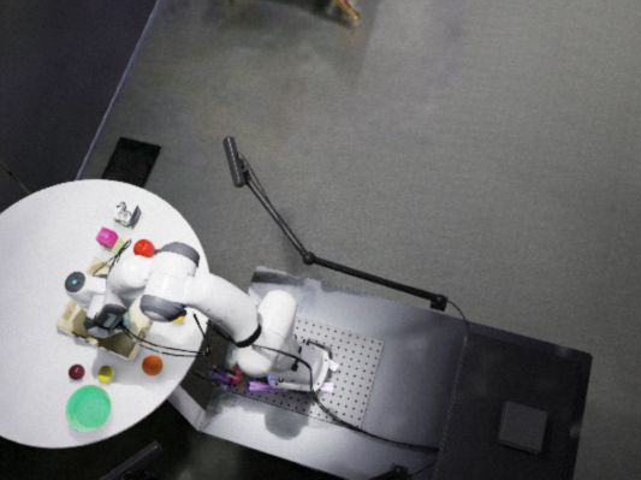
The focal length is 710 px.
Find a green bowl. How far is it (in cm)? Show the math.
Pixel: (89, 413)
Edge pixels: (88, 385), (88, 431)
Span in the image = 431 − 385 = 46 px
Real span ≈ 15.0 cm
Distance from the camera = focal length × real span / span in the image = 710 × 15.0 / 46 = 231.5 cm
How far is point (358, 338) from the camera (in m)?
2.351
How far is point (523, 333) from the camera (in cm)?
309.9
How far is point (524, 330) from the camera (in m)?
3.104
